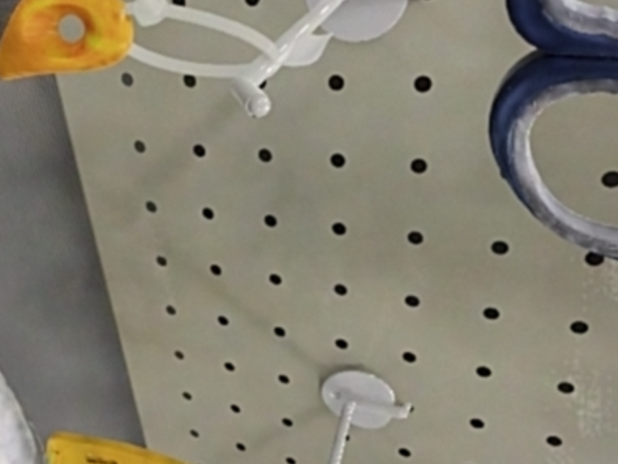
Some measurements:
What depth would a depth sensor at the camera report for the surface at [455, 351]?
That's 23.5cm.
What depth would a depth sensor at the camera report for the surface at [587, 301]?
That's 20.8cm.
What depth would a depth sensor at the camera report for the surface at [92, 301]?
That's 35.4cm.
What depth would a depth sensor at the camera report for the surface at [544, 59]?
That's 9.4cm.
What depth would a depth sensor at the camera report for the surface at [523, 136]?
That's 10.3cm.
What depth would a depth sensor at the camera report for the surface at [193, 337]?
That's 28.0cm.
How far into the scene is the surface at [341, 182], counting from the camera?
21.3cm or so.
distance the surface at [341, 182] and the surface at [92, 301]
Close to 21.8cm.
